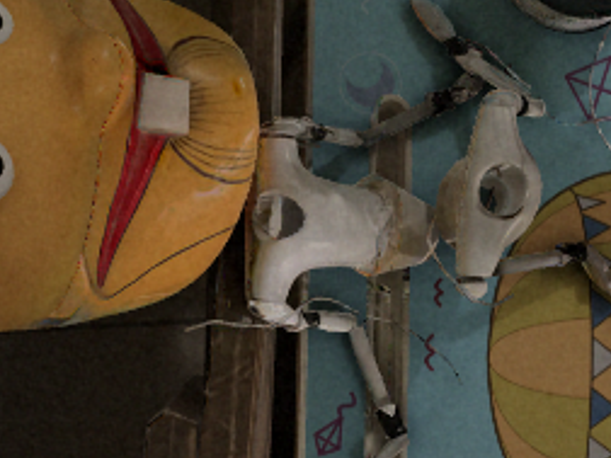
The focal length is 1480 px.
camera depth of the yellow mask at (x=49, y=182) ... 602 millimetres
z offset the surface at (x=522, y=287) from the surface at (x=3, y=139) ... 203 millimetres
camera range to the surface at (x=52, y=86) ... 603 millimetres
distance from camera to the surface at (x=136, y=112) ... 638 millimetres
